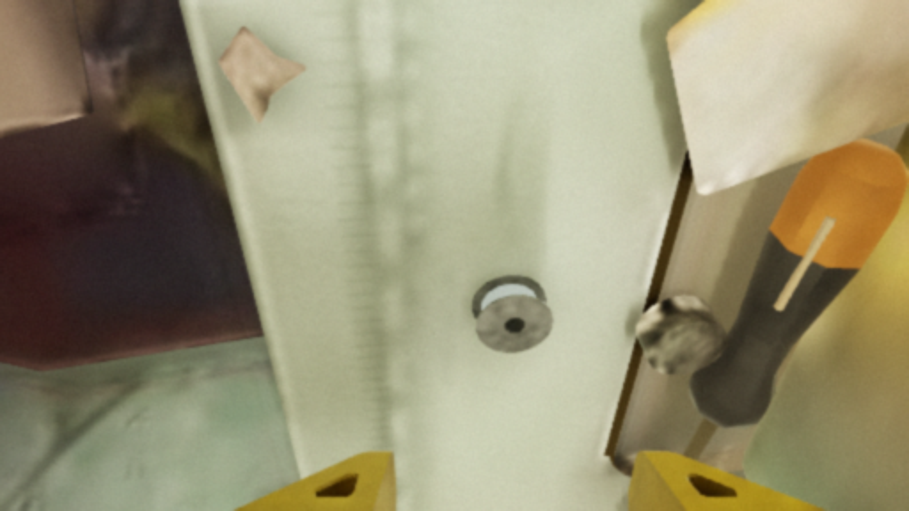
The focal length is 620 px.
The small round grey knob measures 2.3 cm across.
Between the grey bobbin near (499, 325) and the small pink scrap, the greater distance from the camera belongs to the grey bobbin.
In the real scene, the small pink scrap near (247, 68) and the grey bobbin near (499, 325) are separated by 9.1 cm, point to point.
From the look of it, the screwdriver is 14.4 cm from the camera.
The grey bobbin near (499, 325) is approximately 2.0 cm in width.
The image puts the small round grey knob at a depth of 17.2 cm.
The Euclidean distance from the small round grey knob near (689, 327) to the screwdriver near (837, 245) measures 4.3 cm.
